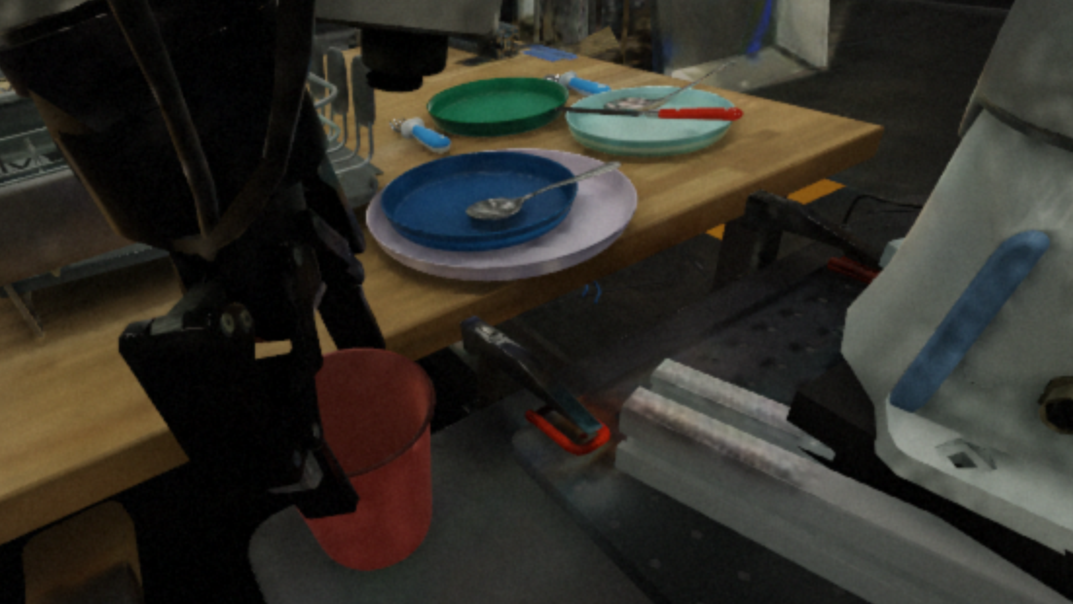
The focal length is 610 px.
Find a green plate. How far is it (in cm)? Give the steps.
Pixel: (478, 98)
Endpoints: (426, 107), (554, 107)
Size in the image = 554 − 426 = 128 px
Actual size ≈ 16.9 cm
Depth = focal length × actual size ÷ size in the image = 610 × 16.9 ÷ 128 = 80.5 cm
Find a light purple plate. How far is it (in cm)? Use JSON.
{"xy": [602, 211], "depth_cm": 56.1}
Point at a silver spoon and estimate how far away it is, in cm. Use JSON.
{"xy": [483, 209], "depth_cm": 57.2}
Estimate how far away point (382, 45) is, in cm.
13.5
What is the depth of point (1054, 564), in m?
0.194
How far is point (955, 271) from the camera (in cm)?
20.4
